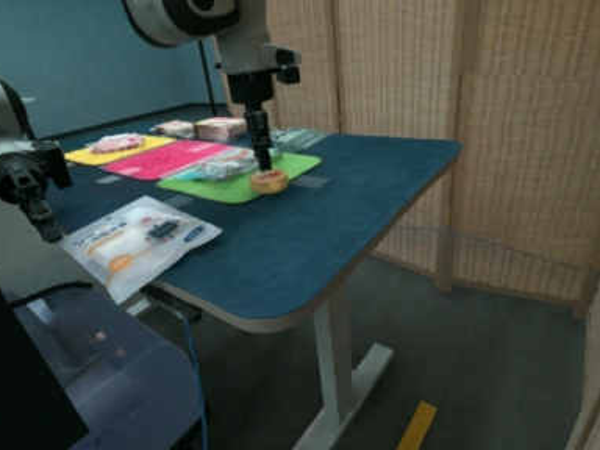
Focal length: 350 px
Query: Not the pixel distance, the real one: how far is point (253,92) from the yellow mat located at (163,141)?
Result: approximately 28.3 inches
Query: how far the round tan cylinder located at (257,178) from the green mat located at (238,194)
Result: approximately 1.9 inches
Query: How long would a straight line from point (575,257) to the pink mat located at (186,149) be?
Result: approximately 51.8 inches
